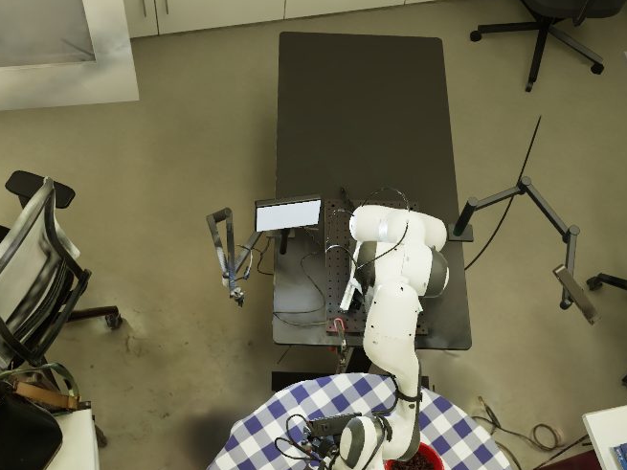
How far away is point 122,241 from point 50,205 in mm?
1013

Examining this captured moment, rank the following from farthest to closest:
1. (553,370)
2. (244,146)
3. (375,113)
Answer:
(244,146)
(553,370)
(375,113)

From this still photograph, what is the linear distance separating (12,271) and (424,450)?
1.281 meters

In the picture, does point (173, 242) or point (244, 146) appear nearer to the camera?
point (173, 242)

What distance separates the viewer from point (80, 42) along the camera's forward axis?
3.372m

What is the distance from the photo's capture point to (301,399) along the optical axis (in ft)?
7.876

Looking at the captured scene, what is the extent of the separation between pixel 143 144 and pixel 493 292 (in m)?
1.622

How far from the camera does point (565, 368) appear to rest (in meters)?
3.315

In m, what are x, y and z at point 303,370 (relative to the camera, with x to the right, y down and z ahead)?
(-0.038, 0.522, 3.218)

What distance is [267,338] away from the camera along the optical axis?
10.716 feet

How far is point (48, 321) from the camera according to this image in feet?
9.165

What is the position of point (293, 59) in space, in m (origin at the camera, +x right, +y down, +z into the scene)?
(-0.072, -0.625, 2.965)

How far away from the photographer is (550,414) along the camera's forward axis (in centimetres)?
322.3

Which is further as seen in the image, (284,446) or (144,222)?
(144,222)

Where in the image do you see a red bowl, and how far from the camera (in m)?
(425, 448), 2.320 m

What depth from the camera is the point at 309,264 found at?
2.594m

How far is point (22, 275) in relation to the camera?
255.8 cm

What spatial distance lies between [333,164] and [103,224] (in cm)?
116.4
